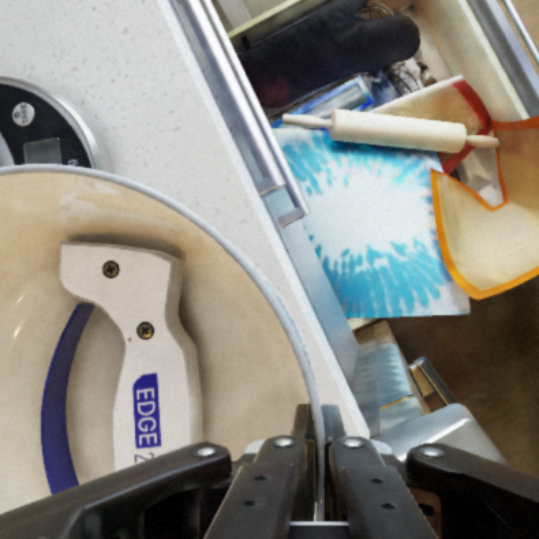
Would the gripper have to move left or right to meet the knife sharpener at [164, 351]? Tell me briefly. Left, judging by the image.
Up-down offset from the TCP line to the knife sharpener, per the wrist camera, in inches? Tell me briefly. Estimate: 1.0 inches up.
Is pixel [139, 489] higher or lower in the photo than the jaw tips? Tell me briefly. Pixel [139, 489] is lower in the photo.
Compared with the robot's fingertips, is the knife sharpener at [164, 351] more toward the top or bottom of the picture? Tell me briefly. The knife sharpener at [164, 351] is closer to the top edge than the robot's fingertips.
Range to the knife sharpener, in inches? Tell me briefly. The knife sharpener sits about 7.2 inches away.
